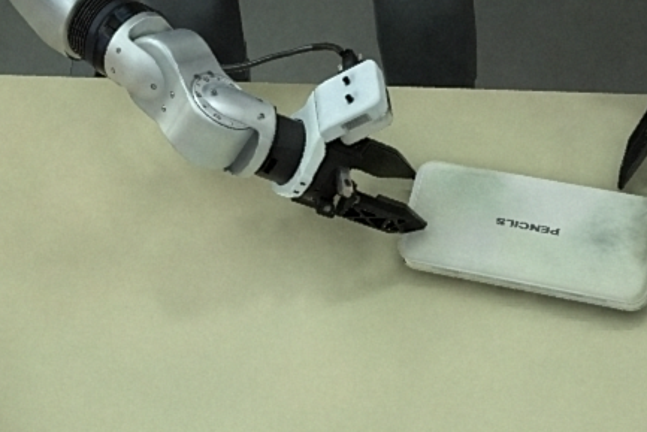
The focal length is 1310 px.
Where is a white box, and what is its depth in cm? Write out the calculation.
Location: (577, 265)
Edges: (521, 289), (542, 179)
Apparent size = sqrt((542 - 521)**2 + (289 - 179)**2) = 112 px
Real size ~ 9.0 cm
Depth = focal length * real size / apparent size = 1310 * 9.0 / 112 = 105.3 cm
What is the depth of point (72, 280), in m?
1.113
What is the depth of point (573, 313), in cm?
103.9
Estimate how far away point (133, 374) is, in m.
1.085
